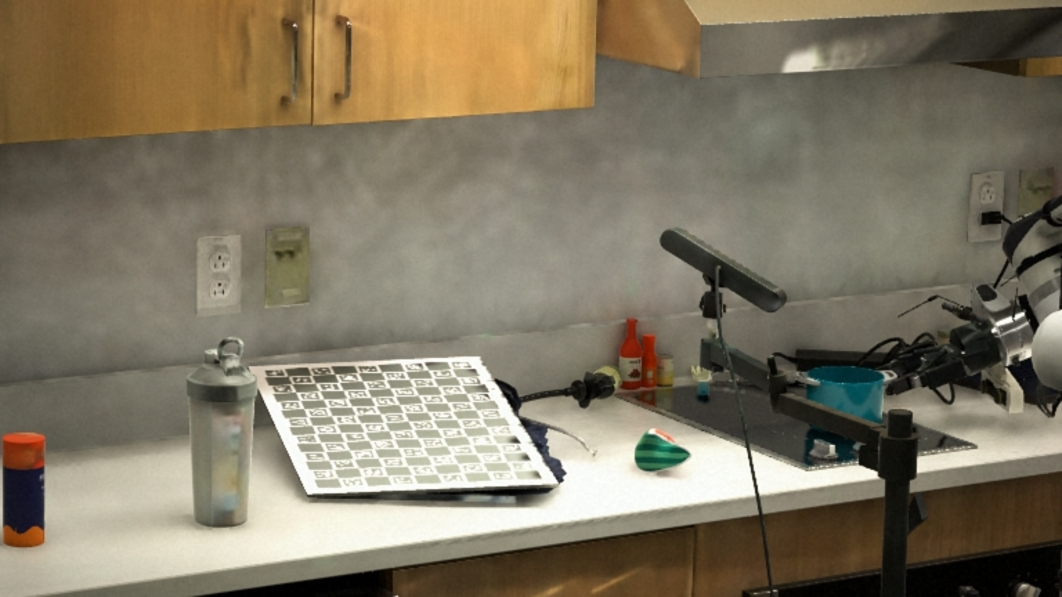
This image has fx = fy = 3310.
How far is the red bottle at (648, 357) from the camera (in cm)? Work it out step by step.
Actual size ~ 8.3 cm
Opposite edges: (648, 334), (648, 388)
Size in pixels = 388 - 334 = 54 px
Depth = focal length * actual size / size in pixels = 3310 * 8.3 / 54 = 508.8 cm
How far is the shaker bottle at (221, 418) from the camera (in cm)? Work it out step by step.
Actual size ~ 24.1 cm
Opposite edges: (221, 341), (221, 527)
Size in pixels = 527 - 341 = 186 px
Depth = focal length * actual size / size in pixels = 3310 * 24.1 / 186 = 428.9 cm
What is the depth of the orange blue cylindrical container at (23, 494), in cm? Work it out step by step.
Actual size ~ 14.1 cm
Opposite edges: (23, 432), (23, 546)
Size in pixels = 546 - 432 = 114 px
Depth = focal length * actual size / size in pixels = 3310 * 14.1 / 114 = 409.4 cm
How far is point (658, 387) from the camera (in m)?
5.04
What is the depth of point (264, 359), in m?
4.71
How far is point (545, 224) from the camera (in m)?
4.94
